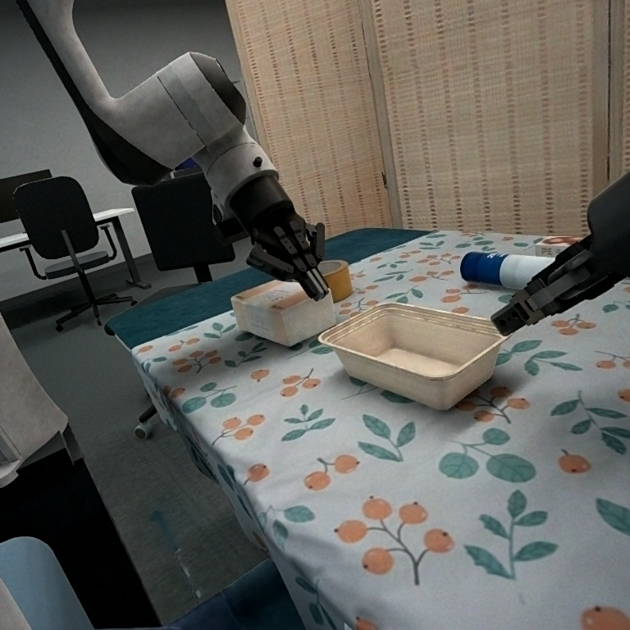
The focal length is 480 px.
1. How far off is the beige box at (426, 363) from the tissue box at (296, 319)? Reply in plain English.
Straight-line distance, the tissue box at (296, 319) to the beige box at (426, 363): 0.200 m.
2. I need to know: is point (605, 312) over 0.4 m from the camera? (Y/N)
Y.
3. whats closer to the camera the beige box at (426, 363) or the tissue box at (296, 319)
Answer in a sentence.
Of the beige box at (426, 363) and the tissue box at (296, 319), the lower depth value goes to the beige box.
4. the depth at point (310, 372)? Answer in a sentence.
Point (310, 372) has a depth from the camera of 0.589 m.
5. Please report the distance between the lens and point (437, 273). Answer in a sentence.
Point (437, 273) lies at roughly 0.829 m from the camera.
